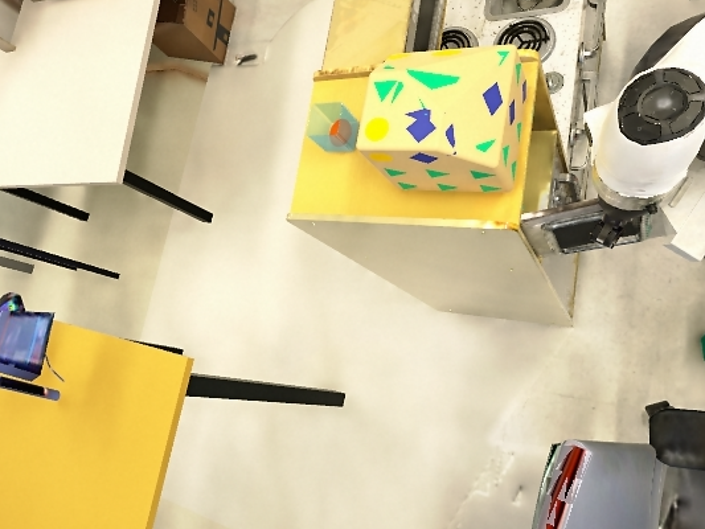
Check whether the distance from the camera to pixel (x=352, y=277) is below 5 metres. Answer yes or no.
Answer:
yes
How far off is the translucent container @ (x=318, y=115) from whoever took this picture?
Answer:
1.04 metres
How far is the patterned cube block @ (x=468, y=90) from where the picture was taken?
Answer:
0.83 metres
